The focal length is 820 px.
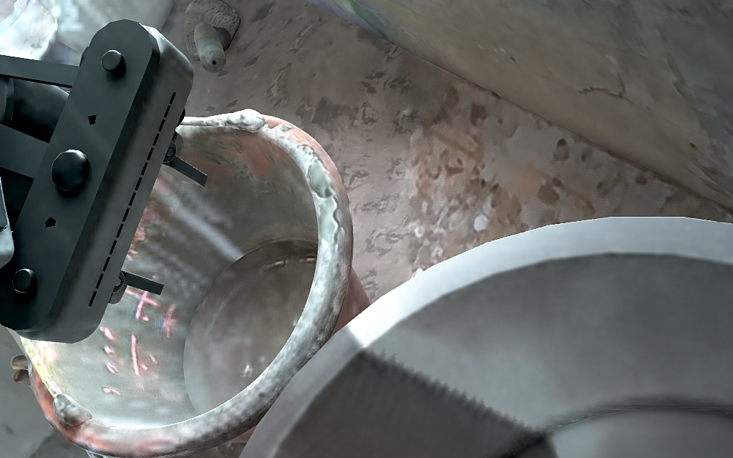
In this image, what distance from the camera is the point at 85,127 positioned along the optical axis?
0.965 feet

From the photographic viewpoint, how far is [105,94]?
0.29 m

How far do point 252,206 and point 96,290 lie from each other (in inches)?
18.20

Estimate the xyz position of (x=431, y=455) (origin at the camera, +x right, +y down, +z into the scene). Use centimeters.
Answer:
(4.6, 16.1, 58.1)

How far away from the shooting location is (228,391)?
752mm

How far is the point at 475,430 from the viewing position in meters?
0.59

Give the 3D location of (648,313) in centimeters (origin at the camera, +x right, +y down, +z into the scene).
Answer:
(16.8, 5.0, 48.6)

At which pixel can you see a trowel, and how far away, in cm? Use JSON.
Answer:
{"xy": [218, 24], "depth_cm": 108.8}

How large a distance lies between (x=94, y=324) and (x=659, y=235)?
0.29 meters

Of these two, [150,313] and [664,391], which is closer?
[664,391]

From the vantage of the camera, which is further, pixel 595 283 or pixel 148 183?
pixel 595 283

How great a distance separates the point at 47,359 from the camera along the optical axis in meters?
0.66

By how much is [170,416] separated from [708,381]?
0.43m

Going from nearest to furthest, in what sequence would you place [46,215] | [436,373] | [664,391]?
[46,215]
[436,373]
[664,391]

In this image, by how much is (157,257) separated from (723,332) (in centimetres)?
50.6

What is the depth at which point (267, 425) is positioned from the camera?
1.634ft

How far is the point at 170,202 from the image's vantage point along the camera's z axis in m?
0.76

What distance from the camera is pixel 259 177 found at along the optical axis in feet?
2.38
